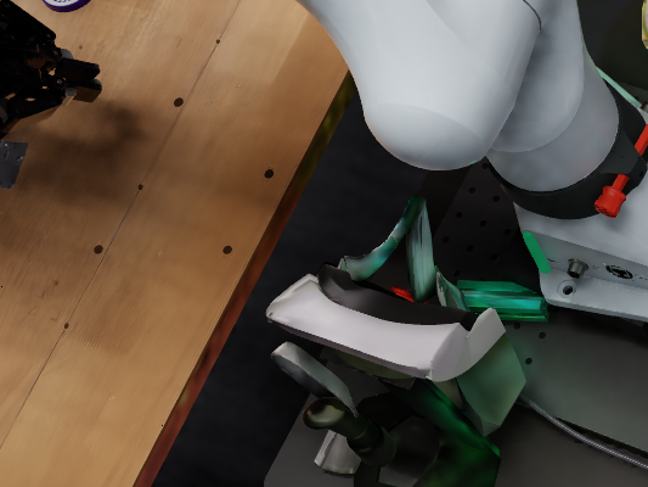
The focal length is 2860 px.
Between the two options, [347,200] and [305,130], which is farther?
[347,200]

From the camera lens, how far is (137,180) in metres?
2.64

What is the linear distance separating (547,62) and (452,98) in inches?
6.08

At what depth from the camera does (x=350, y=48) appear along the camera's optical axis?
81.16 inches

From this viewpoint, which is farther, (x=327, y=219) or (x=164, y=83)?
(x=327, y=219)

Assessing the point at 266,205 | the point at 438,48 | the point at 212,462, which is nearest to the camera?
the point at 438,48

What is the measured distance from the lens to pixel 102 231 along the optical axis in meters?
2.63

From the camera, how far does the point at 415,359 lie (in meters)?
2.21

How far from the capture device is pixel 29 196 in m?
2.68

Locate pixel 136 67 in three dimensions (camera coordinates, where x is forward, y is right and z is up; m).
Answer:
(2.697, -0.177, 0.166)

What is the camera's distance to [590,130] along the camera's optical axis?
86.94 inches

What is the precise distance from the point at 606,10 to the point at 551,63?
399mm

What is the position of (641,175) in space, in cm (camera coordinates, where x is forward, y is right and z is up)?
(225.6, 25.1, 5.3)

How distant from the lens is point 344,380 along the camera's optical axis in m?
2.48

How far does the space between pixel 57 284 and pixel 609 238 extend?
0.59 m

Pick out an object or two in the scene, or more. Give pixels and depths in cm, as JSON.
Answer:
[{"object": "curved shell", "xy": [334, 323], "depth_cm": 223.6}]

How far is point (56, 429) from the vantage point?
8.365ft

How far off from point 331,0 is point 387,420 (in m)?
0.52
